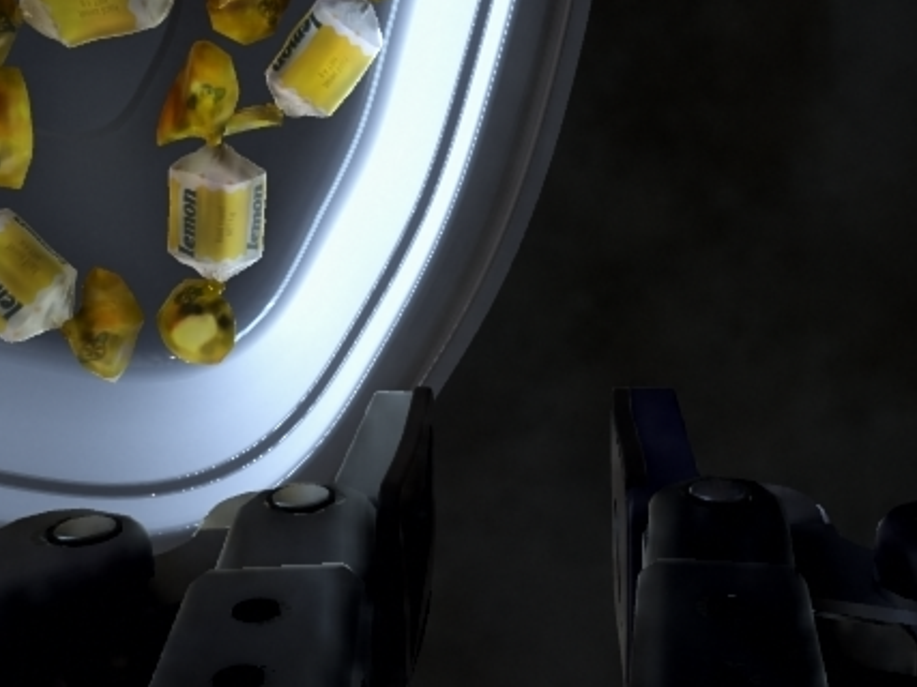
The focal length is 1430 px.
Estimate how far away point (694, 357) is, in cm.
29.5
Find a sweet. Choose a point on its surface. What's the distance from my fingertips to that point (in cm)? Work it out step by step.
Where the fingertips would meet: at (525, 467), depth: about 16.9 cm
Sweet: at (213, 200), depth: about 25.4 cm
Ahead = object depth - fingertip depth = 25.4 - 16.9 = 8.5 cm
Right of the fingertips: about -5.8 cm
Down from the fingertips: about -3.1 cm
Total distance = sqrt(ahead^2 + right^2 + down^2) = sqrt(8.5^2 + (-5.8)^2 + (-3.1)^2) = 10.7 cm
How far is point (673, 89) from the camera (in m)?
0.282
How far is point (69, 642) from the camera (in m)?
0.112
